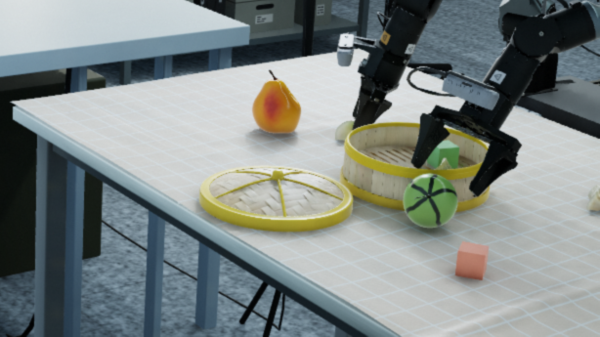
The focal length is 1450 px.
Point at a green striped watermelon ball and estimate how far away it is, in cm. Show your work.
Location: (421, 206)
Edge pixels: (403, 200), (458, 200)
Size in the image = 458 - 403 = 55 px
Actual size: about 7.4 cm
Depth = focal length * actual size / size in the image = 1450 * 7.4 / 55 = 195.1 cm
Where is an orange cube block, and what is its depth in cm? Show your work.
Location: (471, 256)
Edge pixels: (468, 278), (474, 243)
Size in the image = sqrt((474 - 468)^2 + (278 - 243)^2) = 36 px
Actual size: about 4.7 cm
Depth = focal length * actual size / size in the image = 1450 * 4.7 / 36 = 189.3 cm
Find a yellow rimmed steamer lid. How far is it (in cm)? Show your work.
Location: (257, 209)
Edge pixels: (199, 199), (352, 199)
Size in the image = 352 - 199 = 153 px
Actual size: about 21.8 cm
Depth = focal length * actual size / size in the image = 1450 * 21.8 / 153 = 206.6 cm
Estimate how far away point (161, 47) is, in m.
3.01
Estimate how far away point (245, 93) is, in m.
2.57
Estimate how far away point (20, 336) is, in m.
3.21
